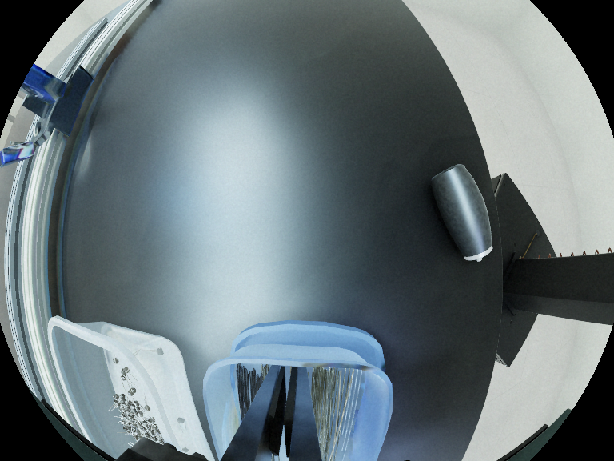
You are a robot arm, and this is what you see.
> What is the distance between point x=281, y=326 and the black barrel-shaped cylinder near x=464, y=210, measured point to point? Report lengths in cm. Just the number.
10.5
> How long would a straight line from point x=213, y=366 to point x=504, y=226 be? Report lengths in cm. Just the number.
88.2
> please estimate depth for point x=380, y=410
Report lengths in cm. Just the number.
7.3
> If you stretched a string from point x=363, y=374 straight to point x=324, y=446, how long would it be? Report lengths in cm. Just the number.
5.5
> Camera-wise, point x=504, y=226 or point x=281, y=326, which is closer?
point x=281, y=326
